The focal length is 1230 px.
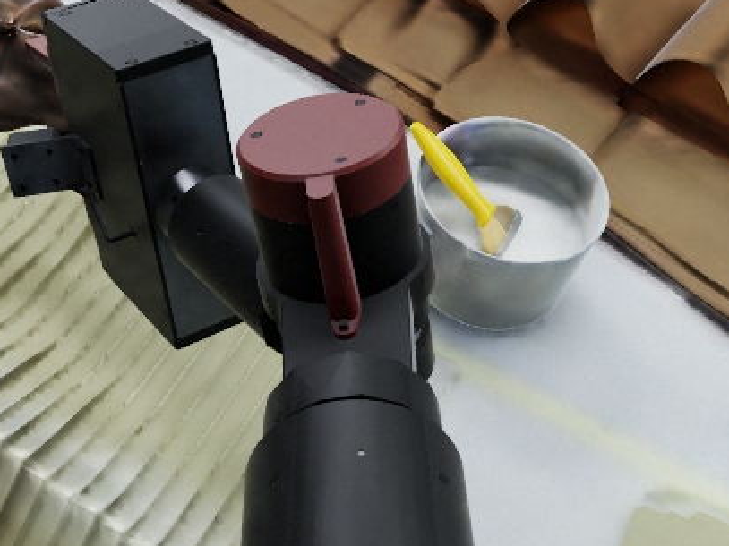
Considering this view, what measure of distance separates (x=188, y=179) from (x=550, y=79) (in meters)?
0.610

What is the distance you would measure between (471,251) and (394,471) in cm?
54.7

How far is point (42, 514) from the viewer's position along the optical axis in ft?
2.409

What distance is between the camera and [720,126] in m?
1.055

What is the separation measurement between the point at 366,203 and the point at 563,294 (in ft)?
1.931

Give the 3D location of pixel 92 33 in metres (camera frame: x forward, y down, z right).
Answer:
(0.522, -0.102, -0.116)

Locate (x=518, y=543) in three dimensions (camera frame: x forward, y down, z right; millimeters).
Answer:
(804, 177, 101)

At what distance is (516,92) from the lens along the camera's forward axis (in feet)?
3.453

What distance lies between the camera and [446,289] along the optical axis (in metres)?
0.883

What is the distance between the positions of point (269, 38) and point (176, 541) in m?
0.482

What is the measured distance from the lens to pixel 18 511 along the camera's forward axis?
733 millimetres

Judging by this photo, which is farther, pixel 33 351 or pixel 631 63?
pixel 631 63

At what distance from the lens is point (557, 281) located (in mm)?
870

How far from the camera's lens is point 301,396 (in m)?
0.330

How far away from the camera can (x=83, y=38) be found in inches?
20.37

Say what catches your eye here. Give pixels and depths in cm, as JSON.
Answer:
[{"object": "yellow handled brush", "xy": [506, 219], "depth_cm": 90.8}]

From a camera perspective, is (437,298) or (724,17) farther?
(724,17)
